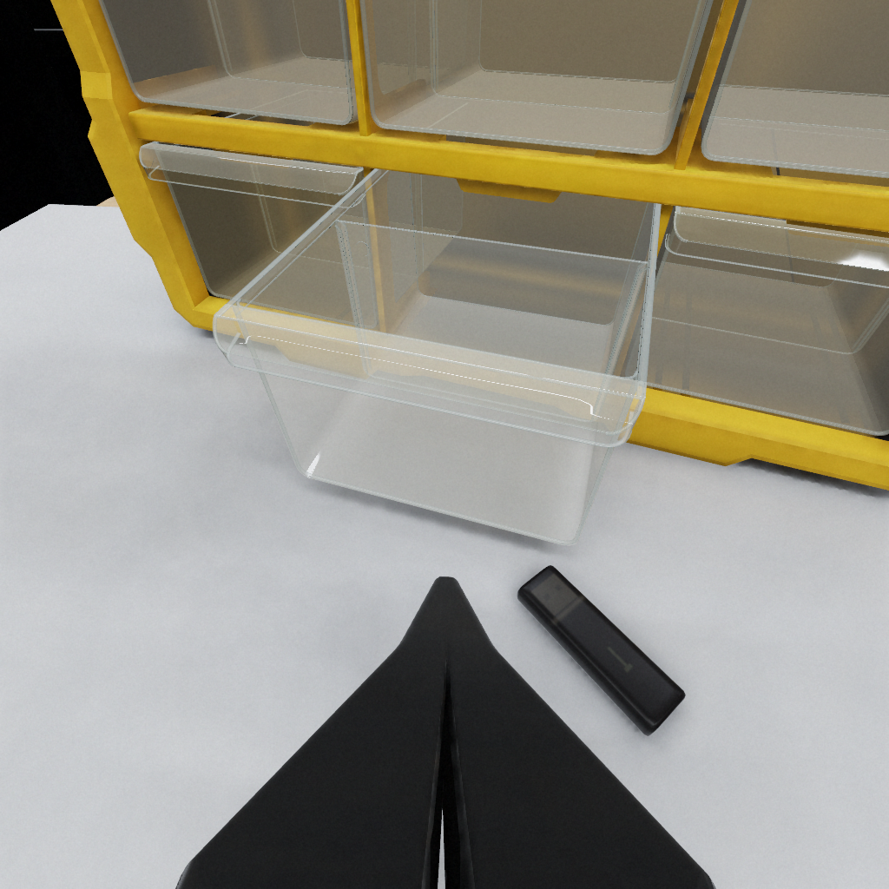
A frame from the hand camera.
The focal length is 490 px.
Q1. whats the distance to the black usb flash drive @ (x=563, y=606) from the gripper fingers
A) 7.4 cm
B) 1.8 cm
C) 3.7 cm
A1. A) 7.4 cm

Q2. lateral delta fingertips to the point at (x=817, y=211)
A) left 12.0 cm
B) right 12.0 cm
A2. B) right 12.0 cm

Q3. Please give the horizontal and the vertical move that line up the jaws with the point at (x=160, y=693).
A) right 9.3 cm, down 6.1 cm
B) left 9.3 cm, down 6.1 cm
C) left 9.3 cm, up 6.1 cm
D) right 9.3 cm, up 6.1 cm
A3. B) left 9.3 cm, down 6.1 cm

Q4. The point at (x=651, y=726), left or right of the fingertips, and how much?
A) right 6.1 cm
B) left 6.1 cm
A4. A) right 6.1 cm

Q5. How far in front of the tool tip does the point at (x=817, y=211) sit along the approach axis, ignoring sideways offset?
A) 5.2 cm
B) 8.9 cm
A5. B) 8.9 cm

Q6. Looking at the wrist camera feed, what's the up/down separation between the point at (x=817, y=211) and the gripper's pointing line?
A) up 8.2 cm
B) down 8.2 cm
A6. A) up 8.2 cm

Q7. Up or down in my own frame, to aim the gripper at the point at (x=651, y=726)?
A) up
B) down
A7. B) down

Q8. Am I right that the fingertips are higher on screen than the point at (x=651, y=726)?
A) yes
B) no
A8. A) yes

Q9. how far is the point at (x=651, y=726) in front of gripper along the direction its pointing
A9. 0.9 cm

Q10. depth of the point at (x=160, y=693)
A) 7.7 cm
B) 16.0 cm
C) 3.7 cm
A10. B) 16.0 cm

